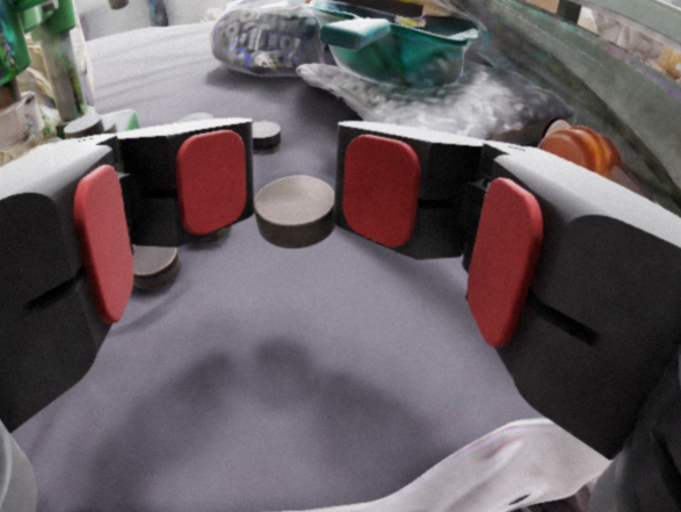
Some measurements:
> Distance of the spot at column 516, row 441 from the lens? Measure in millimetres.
123
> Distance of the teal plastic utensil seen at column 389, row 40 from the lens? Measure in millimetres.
305
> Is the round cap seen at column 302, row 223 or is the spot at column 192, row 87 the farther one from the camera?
spot at column 192, row 87
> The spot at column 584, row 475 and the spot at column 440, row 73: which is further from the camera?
spot at column 440, row 73
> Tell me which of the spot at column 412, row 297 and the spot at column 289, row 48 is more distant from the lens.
spot at column 289, row 48
